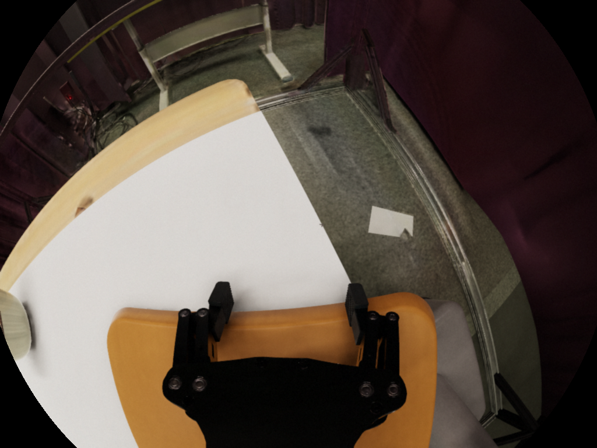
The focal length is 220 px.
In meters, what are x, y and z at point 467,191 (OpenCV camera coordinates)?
(0.850, -0.165, 0.850)

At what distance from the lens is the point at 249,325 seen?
4.57 inches

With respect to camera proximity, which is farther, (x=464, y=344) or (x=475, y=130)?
(x=475, y=130)

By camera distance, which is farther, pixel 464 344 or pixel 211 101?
pixel 464 344

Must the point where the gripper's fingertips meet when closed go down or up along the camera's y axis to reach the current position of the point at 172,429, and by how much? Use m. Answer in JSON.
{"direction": "down", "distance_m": 0.111}

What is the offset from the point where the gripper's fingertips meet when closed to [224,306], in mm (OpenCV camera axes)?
(-35, 2, -14)

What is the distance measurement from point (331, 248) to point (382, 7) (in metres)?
1.30

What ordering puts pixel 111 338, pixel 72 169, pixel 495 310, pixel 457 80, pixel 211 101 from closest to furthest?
pixel 111 338 → pixel 211 101 → pixel 457 80 → pixel 495 310 → pixel 72 169

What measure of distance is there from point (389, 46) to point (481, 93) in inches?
25.58

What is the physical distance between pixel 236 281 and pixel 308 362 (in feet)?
0.27

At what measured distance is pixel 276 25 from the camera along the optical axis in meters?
1.23

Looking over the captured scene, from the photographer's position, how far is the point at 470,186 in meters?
0.82

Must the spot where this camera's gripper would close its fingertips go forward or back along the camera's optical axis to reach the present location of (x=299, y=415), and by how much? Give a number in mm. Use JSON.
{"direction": "back", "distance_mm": 72}

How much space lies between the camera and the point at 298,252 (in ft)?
0.47

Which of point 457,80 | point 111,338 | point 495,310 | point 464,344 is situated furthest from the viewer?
point 495,310

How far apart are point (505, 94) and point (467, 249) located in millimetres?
698

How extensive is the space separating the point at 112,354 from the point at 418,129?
51.81 inches

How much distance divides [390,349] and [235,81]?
0.29 m

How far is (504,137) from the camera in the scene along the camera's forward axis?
0.54 meters

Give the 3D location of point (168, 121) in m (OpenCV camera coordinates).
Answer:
(-0.151, -0.119, 0.202)

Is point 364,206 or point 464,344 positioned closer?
point 464,344

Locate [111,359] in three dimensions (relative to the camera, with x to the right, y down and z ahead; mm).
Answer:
(-149, 108, 103)

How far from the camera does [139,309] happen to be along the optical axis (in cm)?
12.7

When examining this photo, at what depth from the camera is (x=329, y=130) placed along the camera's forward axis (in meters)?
0.95

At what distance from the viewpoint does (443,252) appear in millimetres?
785

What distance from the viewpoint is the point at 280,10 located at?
109.5 cm

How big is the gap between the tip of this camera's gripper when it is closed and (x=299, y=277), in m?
0.02
